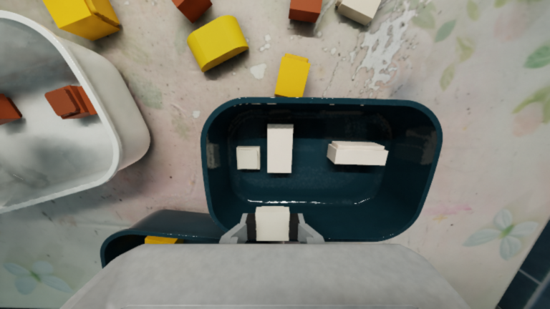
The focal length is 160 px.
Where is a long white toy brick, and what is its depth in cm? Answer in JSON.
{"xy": [275, 155], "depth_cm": 20.5}
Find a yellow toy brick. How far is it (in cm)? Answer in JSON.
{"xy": [287, 73], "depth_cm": 17.3}
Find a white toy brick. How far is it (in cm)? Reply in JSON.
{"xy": [266, 222], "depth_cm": 14.9}
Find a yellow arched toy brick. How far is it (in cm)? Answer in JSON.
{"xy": [223, 32], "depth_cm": 16.9}
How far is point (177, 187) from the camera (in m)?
0.246
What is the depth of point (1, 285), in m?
0.303
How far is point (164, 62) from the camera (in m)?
0.198
